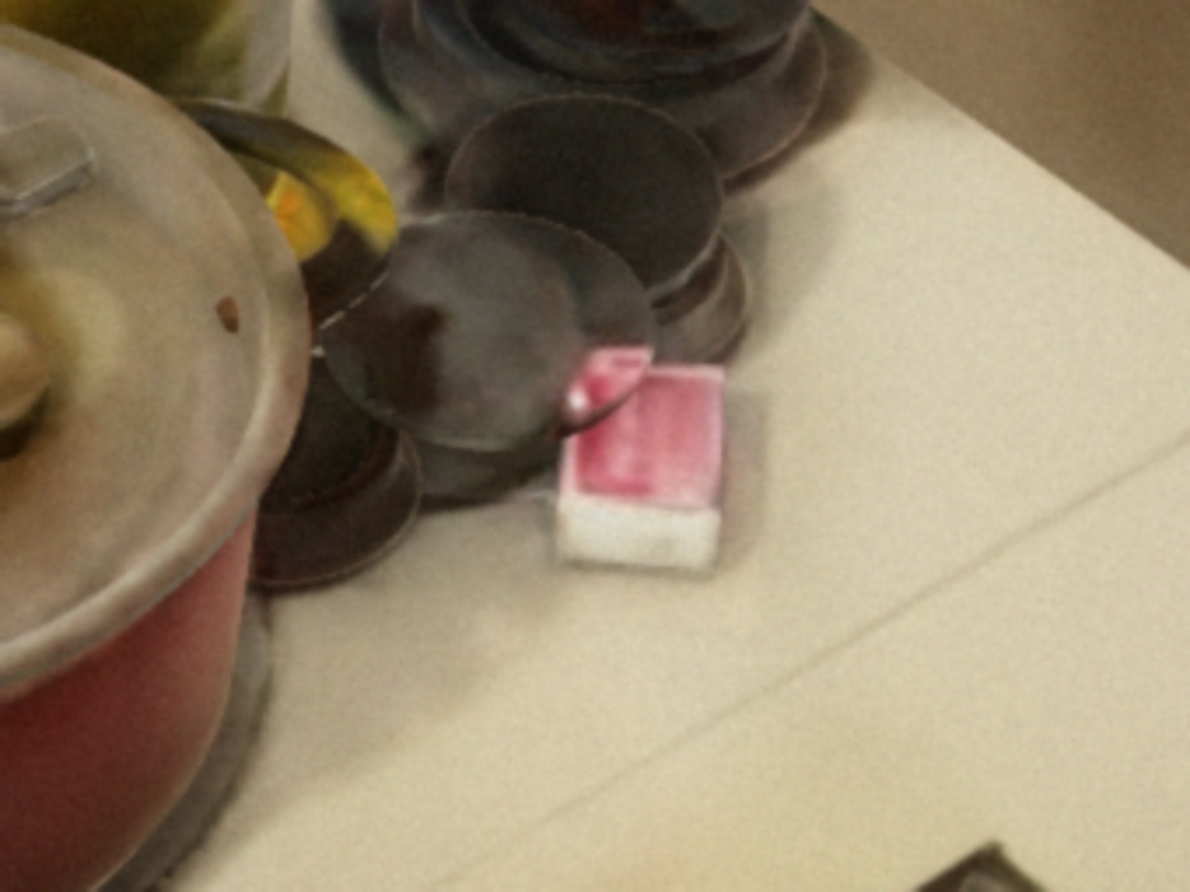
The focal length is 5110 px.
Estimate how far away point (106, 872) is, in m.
1.005
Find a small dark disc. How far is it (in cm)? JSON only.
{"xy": [460, 309], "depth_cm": 113.3}
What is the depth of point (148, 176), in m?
1.061
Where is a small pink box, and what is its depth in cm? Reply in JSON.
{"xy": [621, 487], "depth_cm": 110.4}
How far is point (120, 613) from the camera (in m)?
0.942
